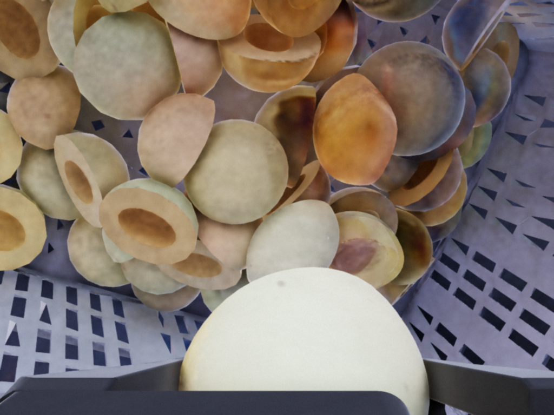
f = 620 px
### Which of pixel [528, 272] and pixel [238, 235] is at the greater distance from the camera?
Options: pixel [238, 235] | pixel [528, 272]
pixel [528, 272]

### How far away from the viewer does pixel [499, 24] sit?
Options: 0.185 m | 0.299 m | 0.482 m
0.482 m

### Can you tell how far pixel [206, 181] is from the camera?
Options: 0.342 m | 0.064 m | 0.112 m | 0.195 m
0.342 m

